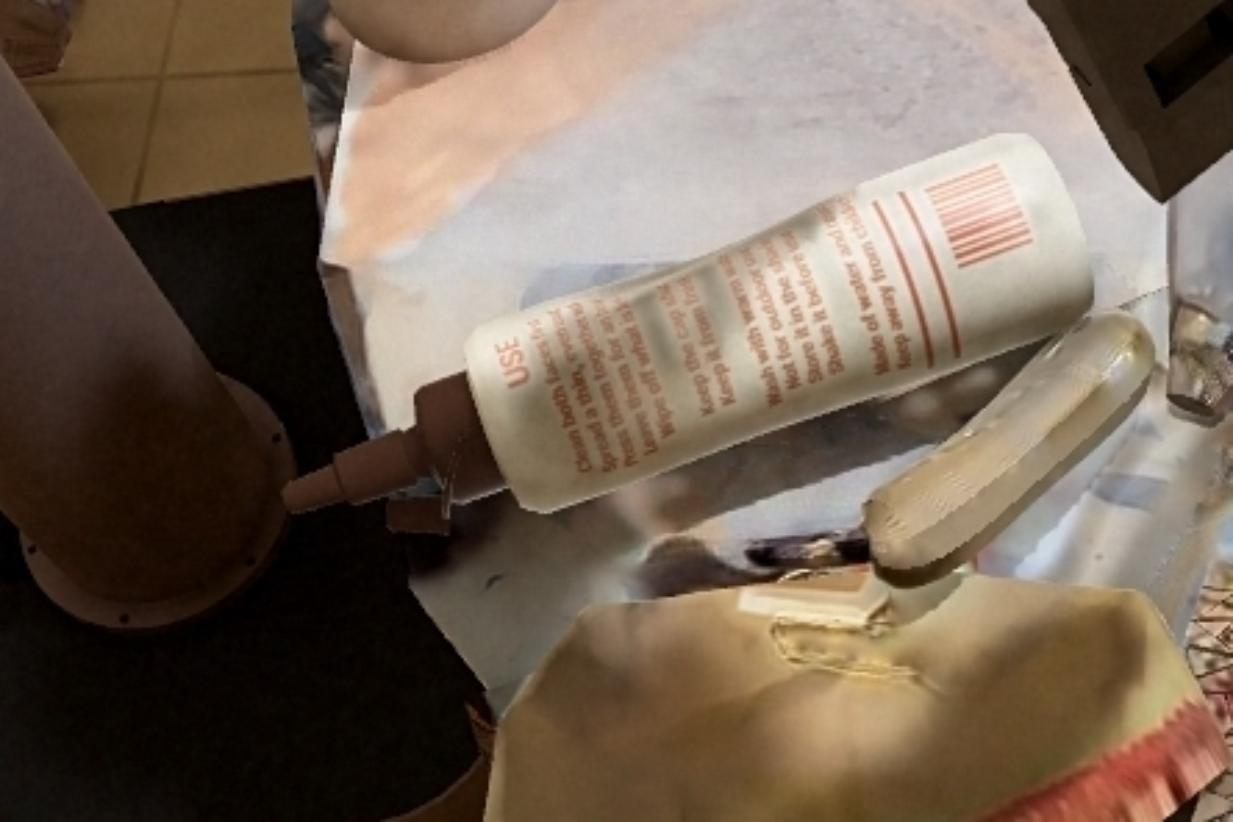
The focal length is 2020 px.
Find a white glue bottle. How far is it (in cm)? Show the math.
Position in the image: (892, 245)
Edge pixels: (486, 430), (1077, 215)
Span in pixels = sqrt((1077 - 486)**2 + (430 - 215)**2) = 629 px
True span ~ 18.4 cm
Depth = focal length * true span / span in pixels = 2020 * 18.4 / 629 = 59.1 cm
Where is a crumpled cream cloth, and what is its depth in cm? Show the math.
Position in the image: (712, 728)
Edge pixels: (488, 788), (1202, 788)
Span in pixels = 1202 - 488 = 714 px
True span ~ 19.7 cm
Depth = focal length * true span / span in pixels = 2020 * 19.7 / 714 = 55.7 cm
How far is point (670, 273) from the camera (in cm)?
62.0
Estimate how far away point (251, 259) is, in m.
1.430
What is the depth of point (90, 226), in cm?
106.1
